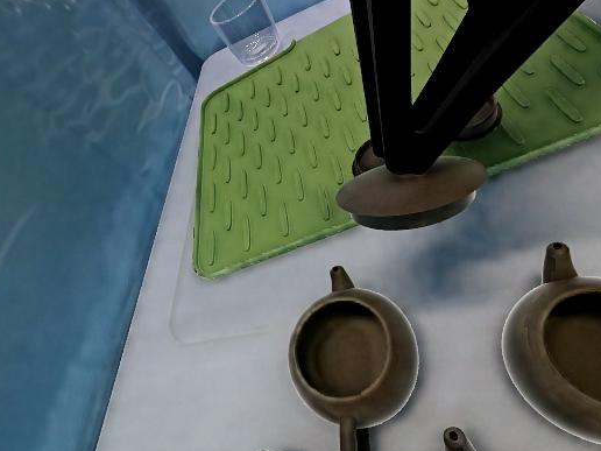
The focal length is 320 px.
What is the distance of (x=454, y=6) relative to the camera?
345 mm

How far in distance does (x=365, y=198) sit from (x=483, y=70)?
0.174ft

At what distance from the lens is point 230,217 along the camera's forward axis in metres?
0.327

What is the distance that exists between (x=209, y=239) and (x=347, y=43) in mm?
290

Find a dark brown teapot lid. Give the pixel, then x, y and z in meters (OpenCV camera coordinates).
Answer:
(382, 209), at (0.029, -0.005, 0.107)

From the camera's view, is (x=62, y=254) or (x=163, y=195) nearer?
(x=62, y=254)

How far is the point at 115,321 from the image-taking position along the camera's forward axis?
31.5 centimetres

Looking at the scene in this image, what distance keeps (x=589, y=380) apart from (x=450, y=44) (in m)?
0.176

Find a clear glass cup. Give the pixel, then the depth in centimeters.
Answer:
(255, 37), 43.3 centimeters

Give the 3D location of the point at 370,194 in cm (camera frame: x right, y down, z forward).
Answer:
(2.7, -1.1, 11.8)

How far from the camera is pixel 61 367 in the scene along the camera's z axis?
0.856ft

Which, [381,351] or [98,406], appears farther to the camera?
[98,406]

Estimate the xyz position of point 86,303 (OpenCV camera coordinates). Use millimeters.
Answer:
(-184, 70, 290)

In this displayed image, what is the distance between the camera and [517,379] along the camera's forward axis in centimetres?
14.4

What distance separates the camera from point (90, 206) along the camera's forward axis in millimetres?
314

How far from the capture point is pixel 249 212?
321mm

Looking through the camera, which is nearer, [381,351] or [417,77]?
[381,351]

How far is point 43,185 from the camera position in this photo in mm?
287

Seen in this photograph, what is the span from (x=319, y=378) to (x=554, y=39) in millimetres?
341
